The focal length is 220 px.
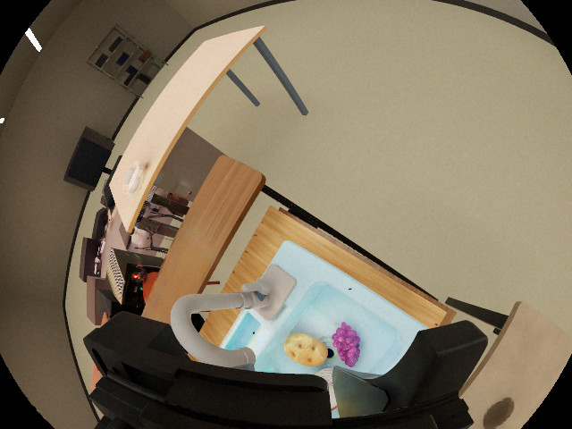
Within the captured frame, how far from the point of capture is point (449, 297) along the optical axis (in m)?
0.785

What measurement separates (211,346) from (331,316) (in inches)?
9.04

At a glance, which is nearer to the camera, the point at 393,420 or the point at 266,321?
the point at 393,420

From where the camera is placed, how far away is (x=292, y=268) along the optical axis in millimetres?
314

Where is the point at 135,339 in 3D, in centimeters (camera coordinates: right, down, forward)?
(-3.6, 3.0, 3.8)

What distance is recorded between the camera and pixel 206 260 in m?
0.376

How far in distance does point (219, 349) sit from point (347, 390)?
107 millimetres

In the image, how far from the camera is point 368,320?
0.295 metres

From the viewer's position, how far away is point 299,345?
11.81 inches

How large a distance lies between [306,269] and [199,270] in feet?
0.673

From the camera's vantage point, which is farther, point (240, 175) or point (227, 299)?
point (240, 175)

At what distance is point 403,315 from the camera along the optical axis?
8.98 inches

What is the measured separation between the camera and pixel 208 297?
211 millimetres

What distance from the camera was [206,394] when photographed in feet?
0.092

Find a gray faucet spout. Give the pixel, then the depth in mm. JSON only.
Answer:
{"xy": [186, 333], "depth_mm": 143}

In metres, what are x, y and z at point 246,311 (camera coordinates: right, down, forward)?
(-0.064, 0.157, 0.327)

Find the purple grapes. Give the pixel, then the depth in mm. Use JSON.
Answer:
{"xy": [346, 353], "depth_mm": 268}

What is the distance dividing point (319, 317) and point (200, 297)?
0.210 metres

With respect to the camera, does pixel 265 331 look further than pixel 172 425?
Yes
